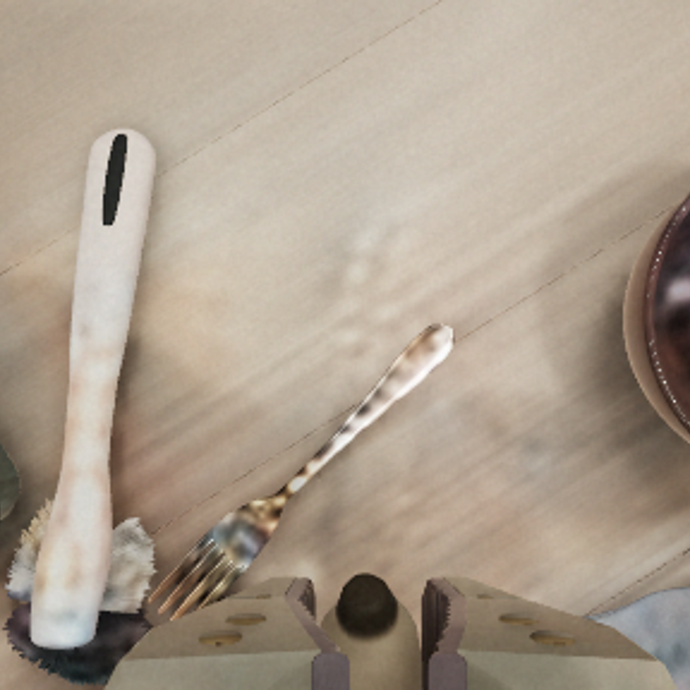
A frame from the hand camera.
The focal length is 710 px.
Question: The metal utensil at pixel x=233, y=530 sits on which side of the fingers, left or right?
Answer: Left

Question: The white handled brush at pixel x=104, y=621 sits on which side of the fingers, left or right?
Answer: Left

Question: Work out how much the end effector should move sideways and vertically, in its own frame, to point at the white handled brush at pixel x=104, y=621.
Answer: Left by 4.6 inches, down by 1.9 inches

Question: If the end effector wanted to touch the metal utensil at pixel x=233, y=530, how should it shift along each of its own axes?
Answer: Left by 2.4 inches, down by 0.4 inches, forward by 6.6 inches

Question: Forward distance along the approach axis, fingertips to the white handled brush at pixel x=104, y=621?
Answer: 5.6 inches

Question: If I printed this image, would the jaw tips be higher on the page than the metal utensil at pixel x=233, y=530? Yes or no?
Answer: No

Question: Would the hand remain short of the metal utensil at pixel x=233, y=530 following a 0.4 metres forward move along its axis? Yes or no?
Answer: No

